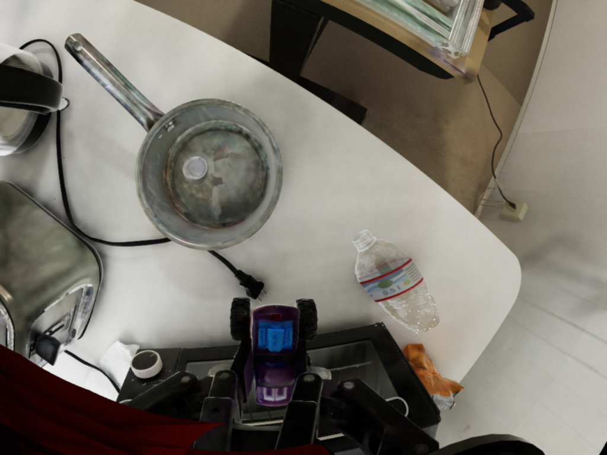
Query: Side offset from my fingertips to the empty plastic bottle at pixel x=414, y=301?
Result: right: 0.166 m
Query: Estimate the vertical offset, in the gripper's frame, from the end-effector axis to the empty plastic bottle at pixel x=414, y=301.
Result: down: 0.052 m
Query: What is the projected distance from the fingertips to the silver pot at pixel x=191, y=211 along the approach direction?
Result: 0.204 m
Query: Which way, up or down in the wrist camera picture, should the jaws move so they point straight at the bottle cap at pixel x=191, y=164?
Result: up
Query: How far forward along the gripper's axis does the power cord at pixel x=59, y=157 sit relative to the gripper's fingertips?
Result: 0.171 m
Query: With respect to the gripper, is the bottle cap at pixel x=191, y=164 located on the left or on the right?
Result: left
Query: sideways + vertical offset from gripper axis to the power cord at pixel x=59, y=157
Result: left: 0.323 m, then up: 0.152 m
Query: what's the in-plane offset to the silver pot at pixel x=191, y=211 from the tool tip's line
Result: left: 0.124 m, then up: 0.069 m
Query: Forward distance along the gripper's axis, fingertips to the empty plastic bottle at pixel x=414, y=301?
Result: 0.203 m
